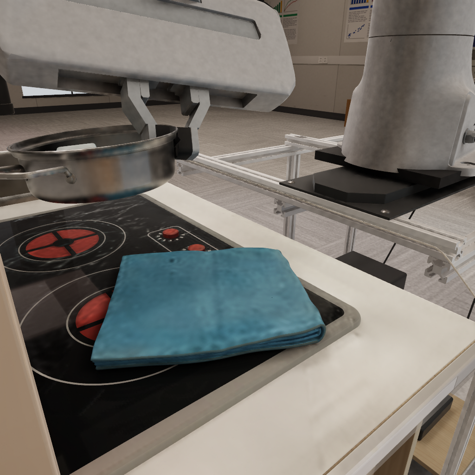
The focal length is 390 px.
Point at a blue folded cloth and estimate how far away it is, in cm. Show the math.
Pixel: (148, 324)
Opposite edges: (106, 312), (309, 298)
Apparent span = √((309 - 106)² + (312 - 298)²) = 203 px
Real span ≈ 10.6 cm
Depth = focal length × real span / apparent span = 390 × 10.6 / 203 = 20.4 cm
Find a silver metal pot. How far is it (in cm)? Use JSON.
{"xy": [101, 168], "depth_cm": 20.6}
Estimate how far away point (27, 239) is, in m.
0.30
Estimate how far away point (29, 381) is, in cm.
7.8
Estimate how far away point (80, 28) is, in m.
0.23
